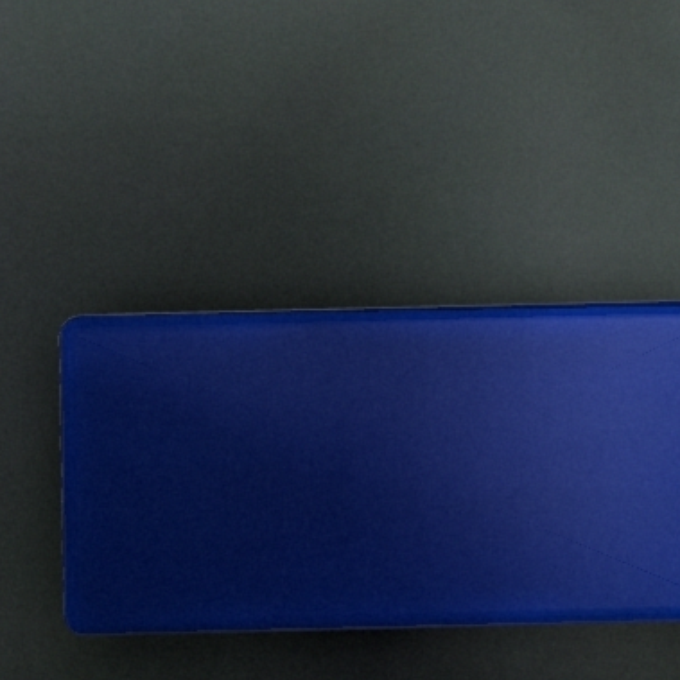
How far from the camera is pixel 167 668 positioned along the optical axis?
13.6 cm

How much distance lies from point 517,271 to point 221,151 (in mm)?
30

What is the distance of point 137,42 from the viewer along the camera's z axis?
0.441 feet

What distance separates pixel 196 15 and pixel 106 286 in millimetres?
27

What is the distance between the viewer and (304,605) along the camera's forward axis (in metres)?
0.12

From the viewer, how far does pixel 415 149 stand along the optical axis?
135 millimetres

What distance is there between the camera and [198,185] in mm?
135

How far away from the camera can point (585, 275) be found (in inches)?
5.36

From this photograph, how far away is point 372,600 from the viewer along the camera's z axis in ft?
0.40

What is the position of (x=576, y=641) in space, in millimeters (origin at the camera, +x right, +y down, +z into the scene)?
(22, 28, 137)

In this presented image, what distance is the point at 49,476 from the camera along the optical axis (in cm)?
13.5

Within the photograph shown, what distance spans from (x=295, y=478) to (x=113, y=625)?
0.02 m

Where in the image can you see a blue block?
(356, 408)

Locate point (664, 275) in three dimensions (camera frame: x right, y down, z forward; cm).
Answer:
(3.0, -0.6, 13.6)
